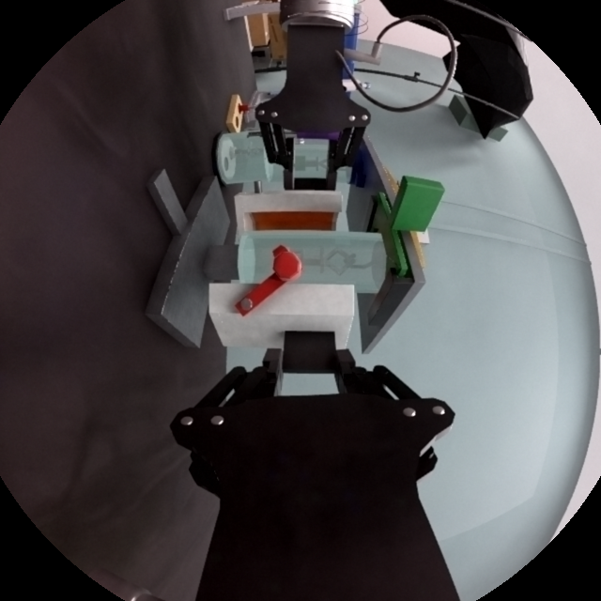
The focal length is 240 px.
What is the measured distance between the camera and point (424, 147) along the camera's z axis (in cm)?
82.1

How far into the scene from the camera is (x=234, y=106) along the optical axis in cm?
34.4

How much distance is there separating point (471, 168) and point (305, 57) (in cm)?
114.8

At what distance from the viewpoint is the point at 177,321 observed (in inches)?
8.71

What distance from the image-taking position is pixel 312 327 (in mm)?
139

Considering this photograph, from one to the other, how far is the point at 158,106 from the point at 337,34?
0.185m

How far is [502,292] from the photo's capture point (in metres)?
0.694

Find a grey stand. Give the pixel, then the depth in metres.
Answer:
(313,337), 0.138 metres

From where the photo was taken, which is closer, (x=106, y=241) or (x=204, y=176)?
(x=106, y=241)

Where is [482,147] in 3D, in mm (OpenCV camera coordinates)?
(976, -820, 838)

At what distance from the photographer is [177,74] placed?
0.166 metres

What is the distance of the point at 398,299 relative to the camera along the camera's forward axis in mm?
145

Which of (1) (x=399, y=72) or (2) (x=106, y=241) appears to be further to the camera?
(1) (x=399, y=72)

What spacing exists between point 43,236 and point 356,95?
1.385m

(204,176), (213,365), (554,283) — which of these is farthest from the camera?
(554,283)

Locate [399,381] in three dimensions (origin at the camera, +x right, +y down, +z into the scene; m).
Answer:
(0.042, 0.034, 0.091)

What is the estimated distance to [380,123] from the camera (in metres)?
0.850

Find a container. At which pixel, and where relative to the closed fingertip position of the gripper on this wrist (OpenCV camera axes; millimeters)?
(215,139), offset (-141, -293, 173)

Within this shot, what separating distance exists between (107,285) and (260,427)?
0.167 metres
